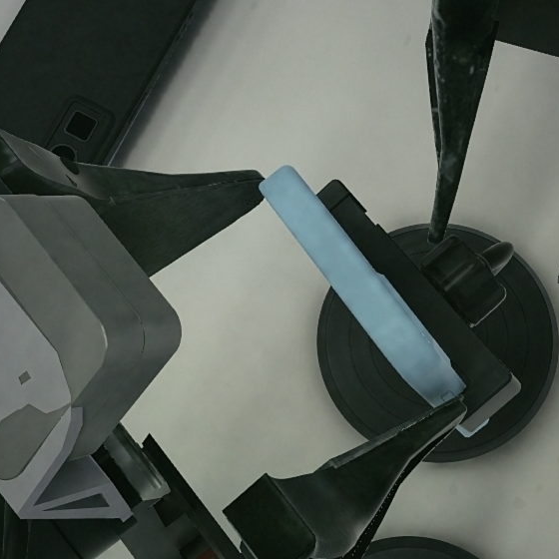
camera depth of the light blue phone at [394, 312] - 34 cm
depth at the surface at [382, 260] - 41 cm
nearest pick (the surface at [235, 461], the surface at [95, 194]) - The surface at [95, 194]
